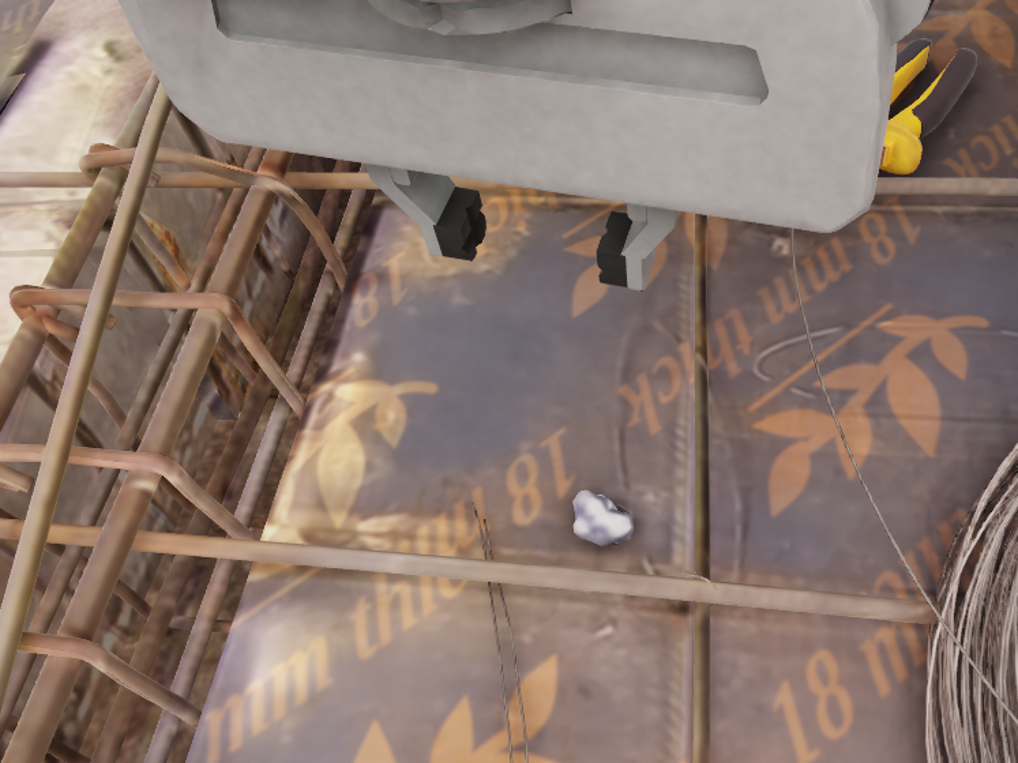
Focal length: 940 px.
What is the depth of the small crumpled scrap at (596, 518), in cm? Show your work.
Real size ≈ 3.5 cm
Endpoints: (573, 507), (631, 536)
Size in the image = √((631 − 573)² + (536 − 507)²) = 65 px
Depth = focal length × real size / size in the image = 940 × 3.5 / 65 = 50.6 cm
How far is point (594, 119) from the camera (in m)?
0.235
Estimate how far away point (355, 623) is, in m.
0.493
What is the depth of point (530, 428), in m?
0.546
